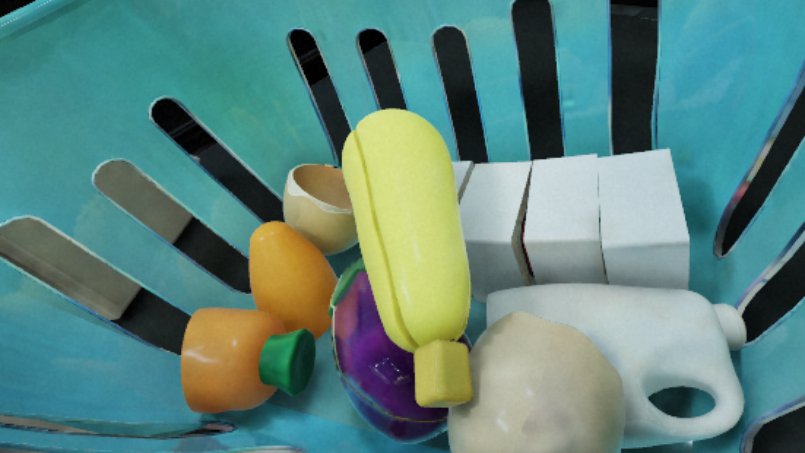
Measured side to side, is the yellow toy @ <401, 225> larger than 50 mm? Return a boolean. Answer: False
